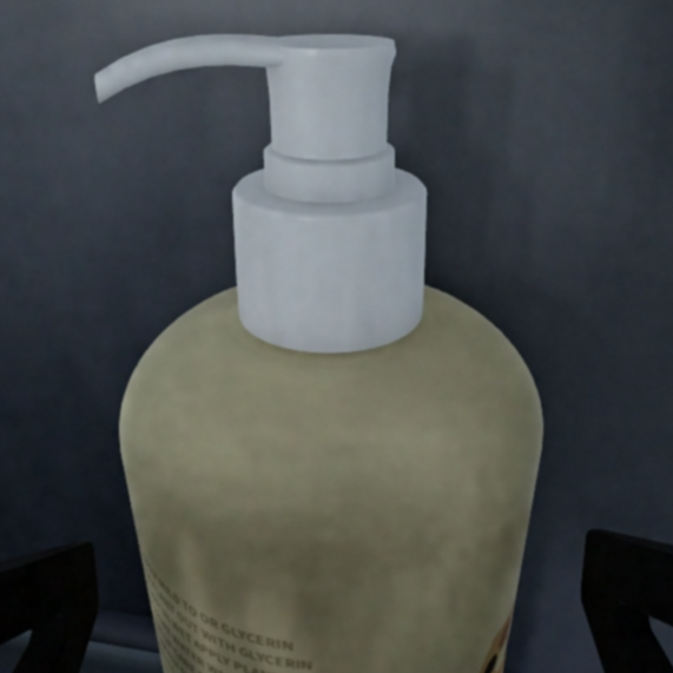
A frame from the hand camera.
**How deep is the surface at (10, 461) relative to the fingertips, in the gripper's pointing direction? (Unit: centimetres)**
Estimated 7.2 centimetres.

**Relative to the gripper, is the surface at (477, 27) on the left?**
no

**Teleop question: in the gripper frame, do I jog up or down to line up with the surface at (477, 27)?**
Go up.

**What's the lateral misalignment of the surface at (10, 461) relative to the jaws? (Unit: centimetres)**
Estimate: 9.3 centimetres to the left.

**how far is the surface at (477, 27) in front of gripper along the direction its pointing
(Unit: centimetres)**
About 2.1 centimetres along the axis.

